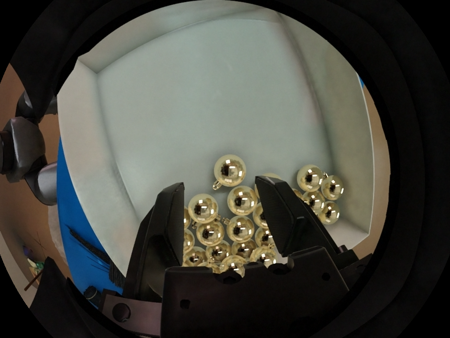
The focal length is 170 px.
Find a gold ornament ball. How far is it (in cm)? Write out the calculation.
Position in the image: (234, 168)
Endpoints: (229, 154), (229, 186)
Apparent size = 186 - 154 = 32 px
Physical size ~ 3.0 cm
Depth = focal length * physical size / apparent size = 170 * 3.0 / 32 = 15.9 cm
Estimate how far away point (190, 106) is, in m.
0.159
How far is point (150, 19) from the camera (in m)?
0.110
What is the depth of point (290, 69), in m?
0.157
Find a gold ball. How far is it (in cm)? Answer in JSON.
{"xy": [307, 172], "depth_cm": 16.1}
